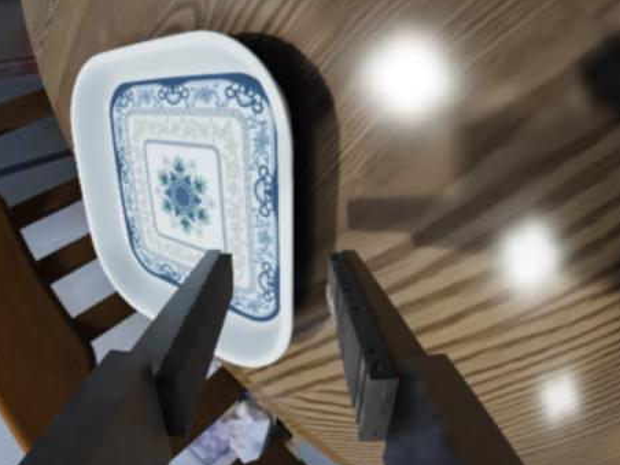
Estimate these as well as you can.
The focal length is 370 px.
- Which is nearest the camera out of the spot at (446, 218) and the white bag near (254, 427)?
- Closer: the spot at (446, 218)
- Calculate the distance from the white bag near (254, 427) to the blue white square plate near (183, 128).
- It comes to 1396 mm.
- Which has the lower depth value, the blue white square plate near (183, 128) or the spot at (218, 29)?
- The spot at (218, 29), by the look of it.
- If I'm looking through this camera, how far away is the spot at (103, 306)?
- It's about 280 mm away.
